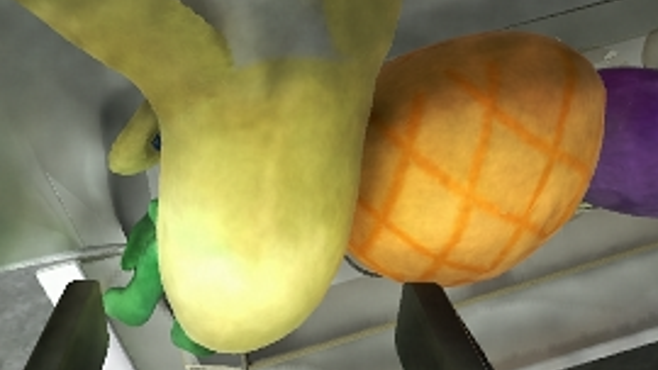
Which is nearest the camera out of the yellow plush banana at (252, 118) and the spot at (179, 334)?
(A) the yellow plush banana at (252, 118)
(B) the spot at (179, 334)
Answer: (A) the yellow plush banana at (252, 118)
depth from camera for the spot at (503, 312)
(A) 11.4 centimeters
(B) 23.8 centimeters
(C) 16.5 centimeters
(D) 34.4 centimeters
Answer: (B) 23.8 centimeters
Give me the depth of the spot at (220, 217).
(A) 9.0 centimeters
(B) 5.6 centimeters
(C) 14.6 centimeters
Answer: (A) 9.0 centimeters
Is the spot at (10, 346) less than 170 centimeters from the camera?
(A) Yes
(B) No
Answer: (A) Yes
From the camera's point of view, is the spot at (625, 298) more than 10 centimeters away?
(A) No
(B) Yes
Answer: (B) Yes
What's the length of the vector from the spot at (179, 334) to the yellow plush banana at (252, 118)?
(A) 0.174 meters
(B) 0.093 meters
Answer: (B) 0.093 meters
